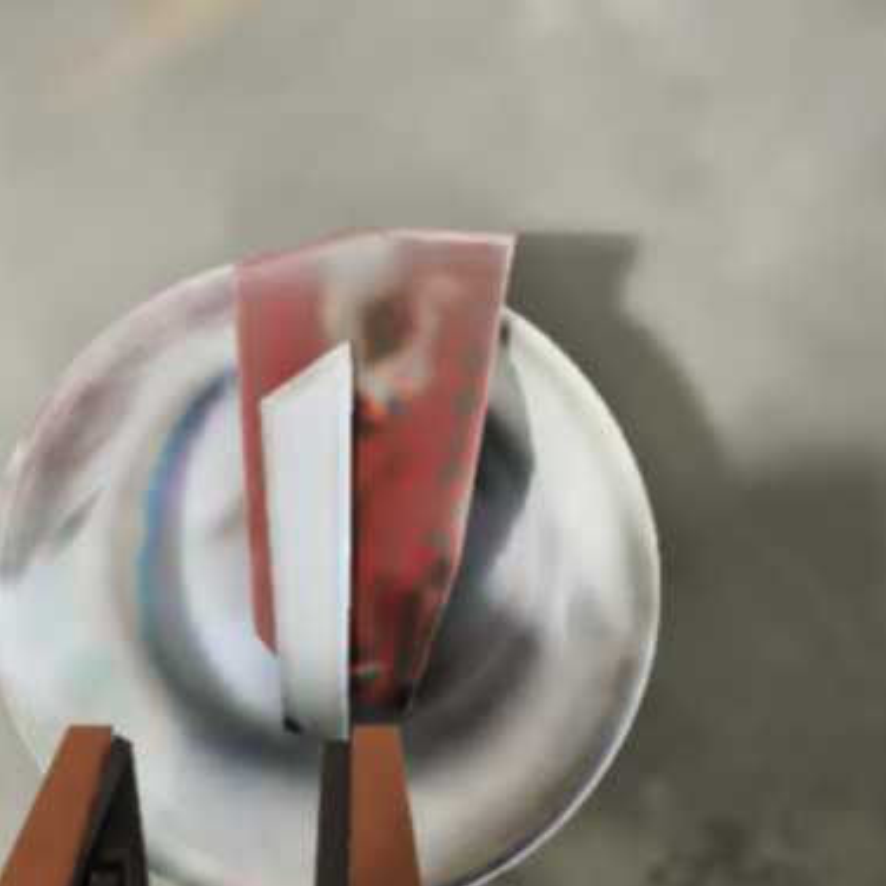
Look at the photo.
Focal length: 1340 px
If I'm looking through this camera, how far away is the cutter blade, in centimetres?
18
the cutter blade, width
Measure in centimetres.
1
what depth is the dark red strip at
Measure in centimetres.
16
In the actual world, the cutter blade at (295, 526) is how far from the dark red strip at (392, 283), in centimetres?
4
